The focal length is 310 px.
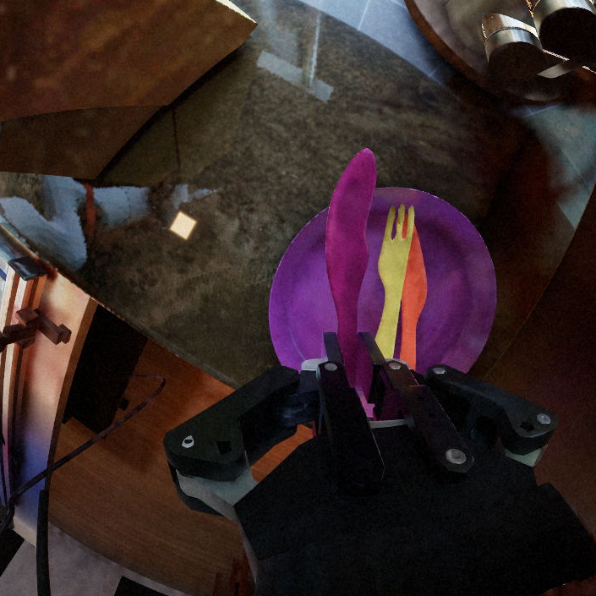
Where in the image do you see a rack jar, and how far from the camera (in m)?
(549,46), 0.095 m

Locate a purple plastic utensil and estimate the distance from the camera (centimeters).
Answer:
(346, 225), 14.3 centimeters

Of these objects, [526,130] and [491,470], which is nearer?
[491,470]

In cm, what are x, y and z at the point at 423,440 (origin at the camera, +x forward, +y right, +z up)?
(7.5, 3.4, -3.9)

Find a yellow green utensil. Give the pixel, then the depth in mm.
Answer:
(393, 279), 229 mm

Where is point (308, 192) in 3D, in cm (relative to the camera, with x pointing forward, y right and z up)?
(22.4, 0.8, 7.8)

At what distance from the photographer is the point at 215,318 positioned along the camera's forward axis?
9.81 inches

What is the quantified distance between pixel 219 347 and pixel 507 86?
329 millimetres

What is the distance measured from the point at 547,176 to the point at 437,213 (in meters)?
0.141

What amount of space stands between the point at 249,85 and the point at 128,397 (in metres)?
1.328

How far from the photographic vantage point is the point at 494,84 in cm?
17.4

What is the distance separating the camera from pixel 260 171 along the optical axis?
21.9 centimetres

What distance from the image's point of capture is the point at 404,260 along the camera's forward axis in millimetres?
222

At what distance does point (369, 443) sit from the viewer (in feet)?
0.240

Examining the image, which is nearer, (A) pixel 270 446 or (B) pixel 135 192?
(A) pixel 270 446

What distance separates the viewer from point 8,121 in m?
0.089

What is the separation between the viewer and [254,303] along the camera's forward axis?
0.246 meters

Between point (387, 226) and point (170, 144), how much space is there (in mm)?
180

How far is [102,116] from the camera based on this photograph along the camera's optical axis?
0.152 metres

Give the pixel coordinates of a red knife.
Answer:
[410,292]

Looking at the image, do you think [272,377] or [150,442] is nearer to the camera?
[272,377]
